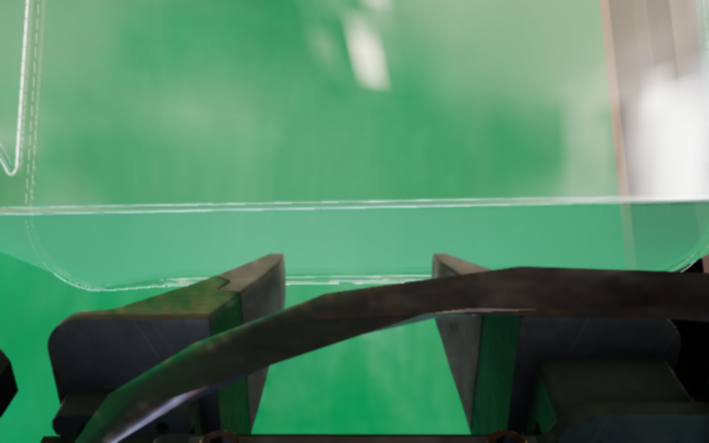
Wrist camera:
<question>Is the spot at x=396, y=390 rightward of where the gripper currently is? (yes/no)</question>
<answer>yes</answer>
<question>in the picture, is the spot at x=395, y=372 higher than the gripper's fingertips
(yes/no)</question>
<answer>no</answer>
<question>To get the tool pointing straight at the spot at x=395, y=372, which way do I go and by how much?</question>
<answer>right 1.6 centimeters and down 8.5 centimeters</answer>
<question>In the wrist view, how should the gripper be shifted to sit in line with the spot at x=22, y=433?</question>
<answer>left 12.3 centimeters and down 8.7 centimeters</answer>
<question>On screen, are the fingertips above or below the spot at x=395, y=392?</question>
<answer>above</answer>
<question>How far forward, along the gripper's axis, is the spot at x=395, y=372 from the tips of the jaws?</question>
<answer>5.9 centimeters</answer>
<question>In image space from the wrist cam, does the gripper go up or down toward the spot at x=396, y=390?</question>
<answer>down</answer>
